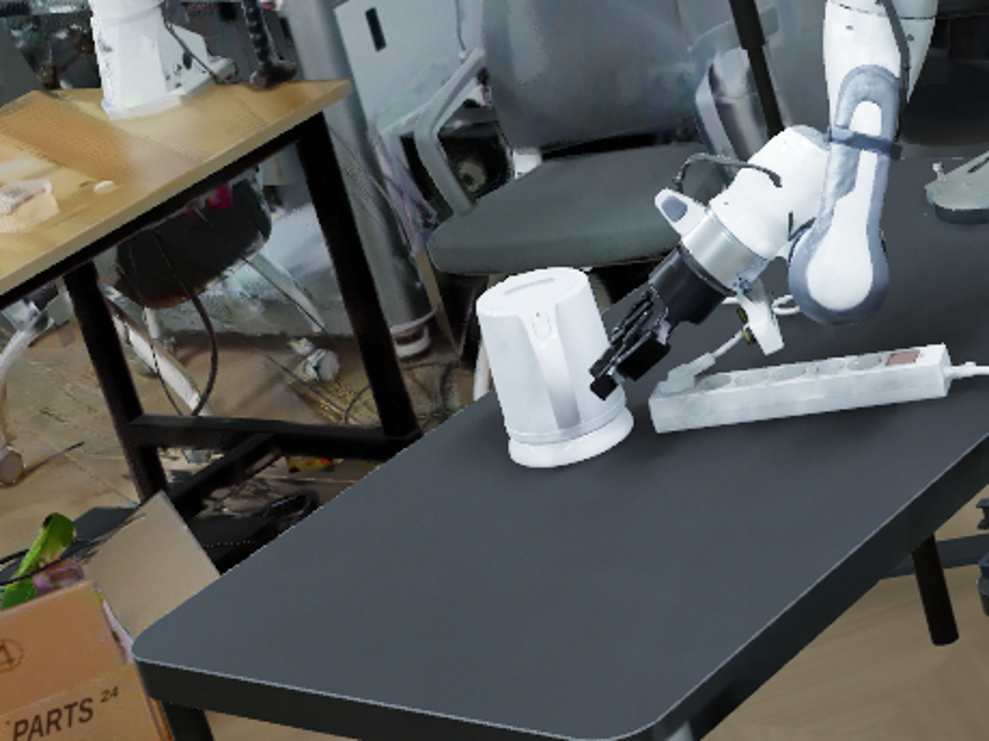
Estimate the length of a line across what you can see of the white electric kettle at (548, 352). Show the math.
Physical span ≈ 18.6 cm
Opposite edges: (528, 274), (572, 439)
Span in pixels = √((572 - 528)² + (439 - 274)²) = 171 px
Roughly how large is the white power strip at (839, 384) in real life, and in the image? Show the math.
Physical span ≈ 35.4 cm
Opposite edges: (651, 409), (975, 366)
Span in pixels = √((975 - 651)² + (409 - 366)²) = 327 px
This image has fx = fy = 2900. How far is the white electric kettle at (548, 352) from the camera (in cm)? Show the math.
Distance from the camera = focal length · physical span / span in pixels = 2900 · 18.6 / 171 = 315.4 cm
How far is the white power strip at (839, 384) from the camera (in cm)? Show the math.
Distance from the camera = focal length · physical span / span in pixels = 2900 · 35.4 / 327 = 313.9 cm
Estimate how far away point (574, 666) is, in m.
2.67
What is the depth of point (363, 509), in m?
3.13
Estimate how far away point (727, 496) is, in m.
2.93
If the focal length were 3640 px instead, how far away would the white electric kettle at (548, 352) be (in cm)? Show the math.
Distance from the camera = focal length · physical span / span in pixels = 3640 · 18.6 / 171 = 395.9 cm
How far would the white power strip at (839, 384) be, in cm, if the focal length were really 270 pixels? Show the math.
Distance from the camera = focal length · physical span / span in pixels = 270 · 35.4 / 327 = 29.2 cm
